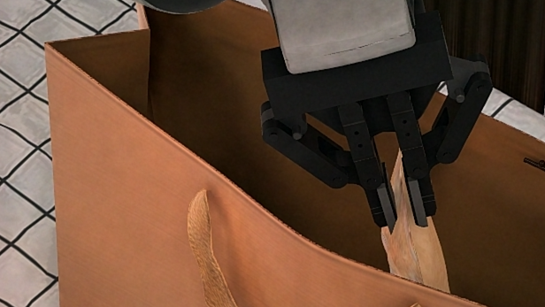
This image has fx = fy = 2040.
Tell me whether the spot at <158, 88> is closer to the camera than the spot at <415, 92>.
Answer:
No.
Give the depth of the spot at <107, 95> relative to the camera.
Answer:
Approximately 118.6 cm.
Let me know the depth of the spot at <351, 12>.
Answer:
Approximately 97.3 cm.
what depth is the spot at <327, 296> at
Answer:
Approximately 114.7 cm.
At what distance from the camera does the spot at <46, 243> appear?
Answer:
Approximately 144.8 cm.
